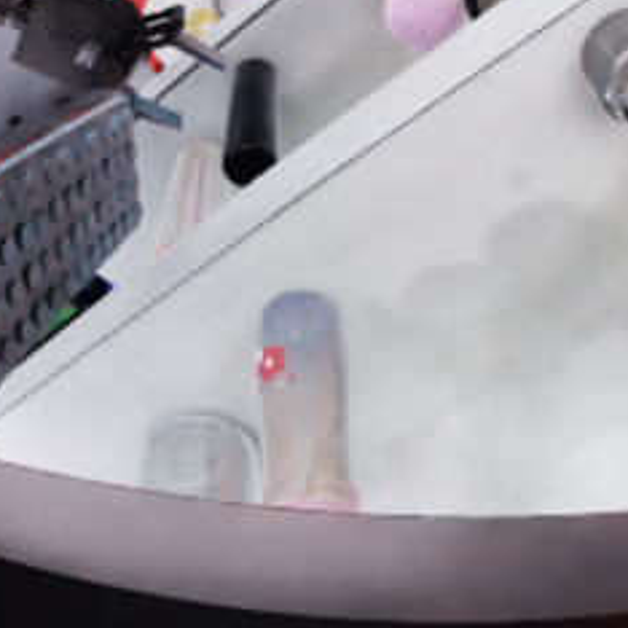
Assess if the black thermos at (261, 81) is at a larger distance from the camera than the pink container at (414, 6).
yep
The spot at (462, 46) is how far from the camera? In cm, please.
About 36.0cm.
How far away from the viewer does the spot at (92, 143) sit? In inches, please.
3.4in, roughly.
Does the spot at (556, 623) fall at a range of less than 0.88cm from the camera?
nope
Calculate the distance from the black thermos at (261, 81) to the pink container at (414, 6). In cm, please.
~21.2cm
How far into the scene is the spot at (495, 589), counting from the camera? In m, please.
The camera is 0.023m from the spot at (495, 589).
